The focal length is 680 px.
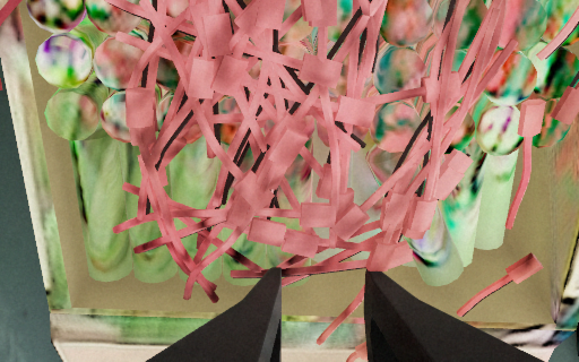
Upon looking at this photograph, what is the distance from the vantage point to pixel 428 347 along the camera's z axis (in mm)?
118

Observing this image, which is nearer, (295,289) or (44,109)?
(44,109)

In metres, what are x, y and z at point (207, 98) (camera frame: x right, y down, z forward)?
(-0.019, -0.019, 0.155)

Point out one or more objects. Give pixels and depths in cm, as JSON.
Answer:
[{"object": "red ties", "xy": [414, 208], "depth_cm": 16.9}]

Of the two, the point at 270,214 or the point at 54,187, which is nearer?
the point at 270,214

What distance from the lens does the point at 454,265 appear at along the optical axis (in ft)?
0.70

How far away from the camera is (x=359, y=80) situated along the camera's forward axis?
15.4cm

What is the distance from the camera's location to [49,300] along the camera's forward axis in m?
0.20

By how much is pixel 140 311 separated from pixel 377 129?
0.296 ft

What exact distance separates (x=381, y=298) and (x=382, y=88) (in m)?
0.05

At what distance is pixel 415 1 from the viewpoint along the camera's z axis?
0.17 meters

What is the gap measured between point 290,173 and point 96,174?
0.182ft

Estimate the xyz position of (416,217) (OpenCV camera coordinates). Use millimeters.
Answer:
(32, 9, 170)

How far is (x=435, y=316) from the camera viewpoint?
13.6 cm

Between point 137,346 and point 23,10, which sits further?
point 137,346

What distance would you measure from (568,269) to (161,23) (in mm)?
136

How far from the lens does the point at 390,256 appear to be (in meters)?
0.18

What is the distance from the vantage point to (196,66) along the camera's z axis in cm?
14.7
